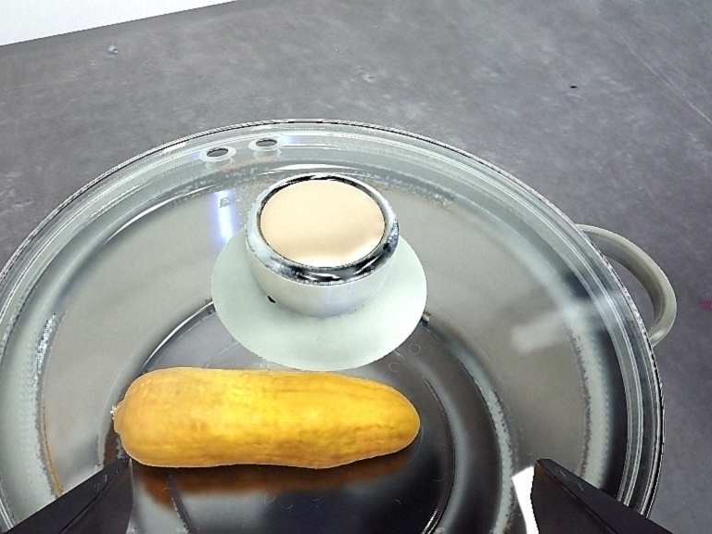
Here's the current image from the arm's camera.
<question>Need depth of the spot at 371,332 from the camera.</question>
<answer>7.5 in</answer>
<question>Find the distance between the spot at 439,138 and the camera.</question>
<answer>20.9 in</answer>
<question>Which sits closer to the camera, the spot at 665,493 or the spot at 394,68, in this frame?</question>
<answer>the spot at 665,493</answer>
